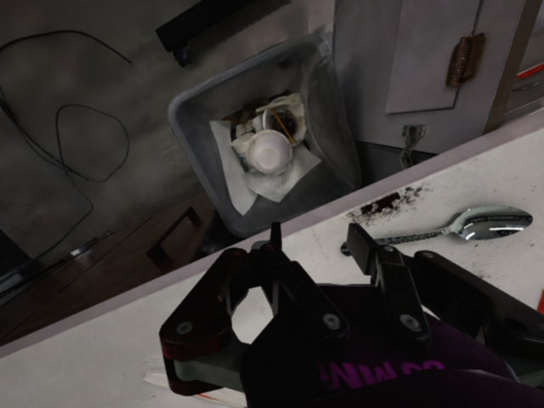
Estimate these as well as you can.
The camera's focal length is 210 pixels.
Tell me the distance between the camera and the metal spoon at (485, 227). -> That's 240 mm.
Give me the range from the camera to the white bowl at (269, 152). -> Estimated at 644 mm.
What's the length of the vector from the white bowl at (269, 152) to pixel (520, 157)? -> About 511 mm, straight-line.
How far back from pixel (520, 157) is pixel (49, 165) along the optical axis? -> Depth difference is 839 mm.
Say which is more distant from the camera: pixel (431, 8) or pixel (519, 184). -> That's pixel (431, 8).
